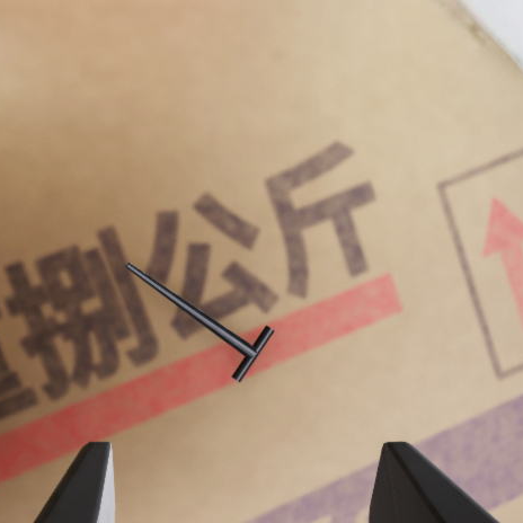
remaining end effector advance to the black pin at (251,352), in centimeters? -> 20.4 centimeters
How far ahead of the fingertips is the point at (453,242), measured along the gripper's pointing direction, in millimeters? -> 247 millimeters
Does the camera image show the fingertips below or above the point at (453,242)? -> Below
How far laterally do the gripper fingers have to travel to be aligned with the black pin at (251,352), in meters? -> Right: 0.028 meters
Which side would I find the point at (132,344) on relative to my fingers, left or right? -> Left
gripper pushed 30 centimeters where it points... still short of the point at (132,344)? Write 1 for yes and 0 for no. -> 0
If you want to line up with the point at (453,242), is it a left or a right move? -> Right
